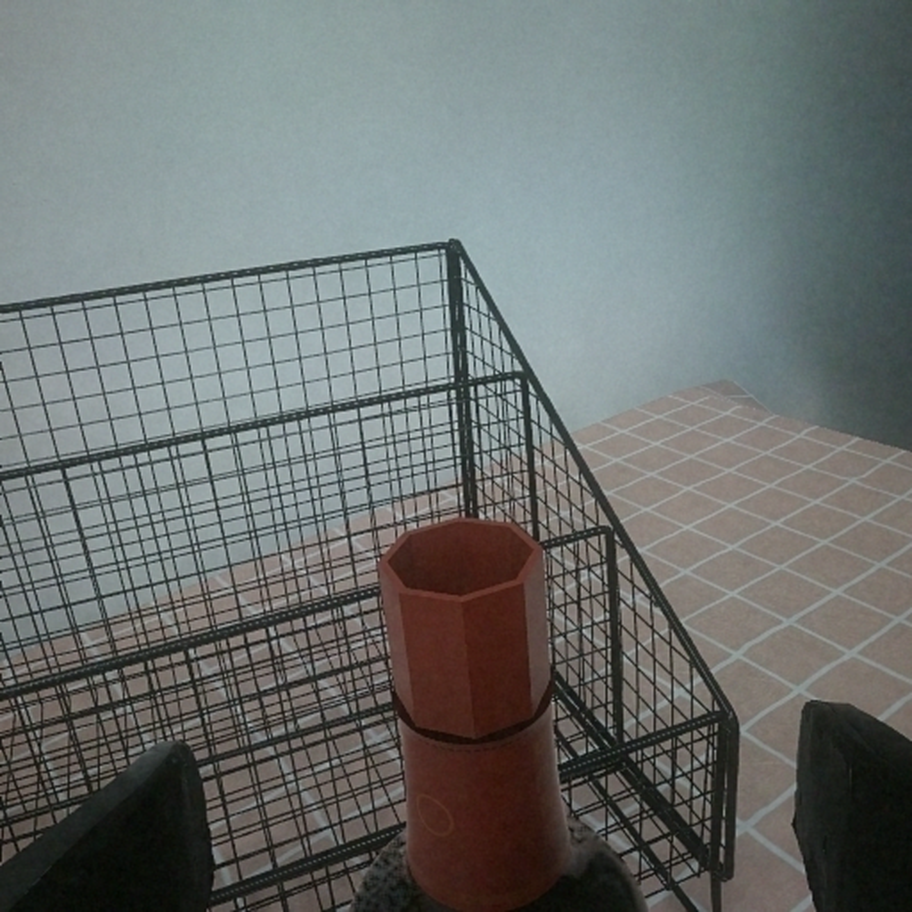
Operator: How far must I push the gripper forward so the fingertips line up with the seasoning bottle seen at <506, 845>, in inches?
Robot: 0.8 inches
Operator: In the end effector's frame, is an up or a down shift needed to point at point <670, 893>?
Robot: down
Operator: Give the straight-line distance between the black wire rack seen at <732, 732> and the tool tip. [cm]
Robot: 18.9 centimeters
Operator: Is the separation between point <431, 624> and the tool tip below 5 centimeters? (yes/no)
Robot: yes
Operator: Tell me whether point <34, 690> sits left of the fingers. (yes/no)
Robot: yes
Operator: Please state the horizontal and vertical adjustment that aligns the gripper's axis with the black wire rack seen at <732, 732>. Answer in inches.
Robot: right 3.1 inches / down 3.5 inches
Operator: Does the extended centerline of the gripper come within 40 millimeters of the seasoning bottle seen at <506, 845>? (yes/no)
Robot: yes
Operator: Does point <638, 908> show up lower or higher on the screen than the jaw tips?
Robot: lower
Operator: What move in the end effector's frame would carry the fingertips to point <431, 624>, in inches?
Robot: left 0.4 inches / up 0.5 inches / forward 0.6 inches
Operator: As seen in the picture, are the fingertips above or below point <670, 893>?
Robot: above
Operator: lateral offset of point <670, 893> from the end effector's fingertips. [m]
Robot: right 0.076 meters
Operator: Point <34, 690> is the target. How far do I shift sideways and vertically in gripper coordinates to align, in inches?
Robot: left 5.4 inches / down 2.7 inches
